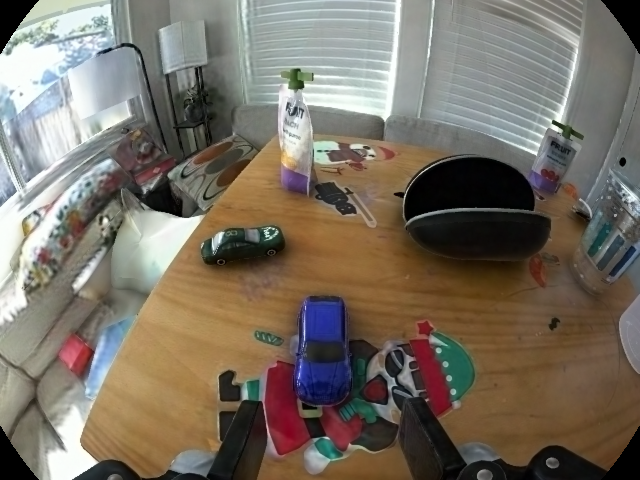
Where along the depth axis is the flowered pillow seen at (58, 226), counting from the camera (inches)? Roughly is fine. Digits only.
24
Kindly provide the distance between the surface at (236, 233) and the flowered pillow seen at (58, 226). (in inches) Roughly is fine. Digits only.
41
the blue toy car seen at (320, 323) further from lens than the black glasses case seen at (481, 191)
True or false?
False
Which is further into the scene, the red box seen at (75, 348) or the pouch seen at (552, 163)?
red box
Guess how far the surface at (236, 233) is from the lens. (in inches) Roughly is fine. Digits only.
8
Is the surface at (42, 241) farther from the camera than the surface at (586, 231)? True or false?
True
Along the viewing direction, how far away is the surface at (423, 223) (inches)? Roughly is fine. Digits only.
8
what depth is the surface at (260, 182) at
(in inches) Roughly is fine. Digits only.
12
